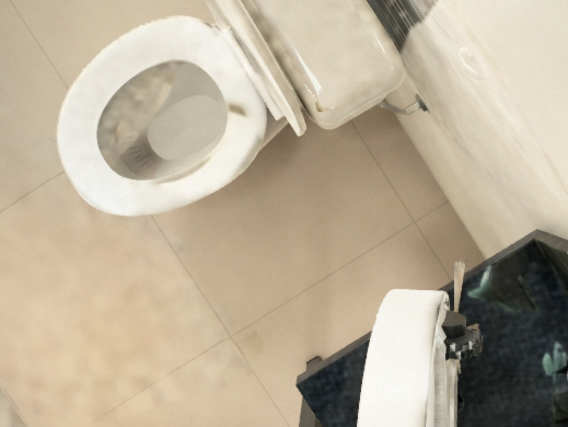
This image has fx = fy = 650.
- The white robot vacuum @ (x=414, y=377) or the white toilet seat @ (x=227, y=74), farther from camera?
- the white toilet seat
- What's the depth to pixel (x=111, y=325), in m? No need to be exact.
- roughly 1.8 m
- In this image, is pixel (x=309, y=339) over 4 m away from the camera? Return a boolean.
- false
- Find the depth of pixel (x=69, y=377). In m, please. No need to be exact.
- roughly 1.9 m
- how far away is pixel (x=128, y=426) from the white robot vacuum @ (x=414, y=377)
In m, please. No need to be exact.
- roughly 1.4 m
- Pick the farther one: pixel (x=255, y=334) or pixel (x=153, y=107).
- pixel (x=255, y=334)
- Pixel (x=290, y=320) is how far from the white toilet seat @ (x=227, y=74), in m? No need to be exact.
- roughly 0.8 m
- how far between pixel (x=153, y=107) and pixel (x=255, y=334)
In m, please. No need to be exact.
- roughly 0.7 m
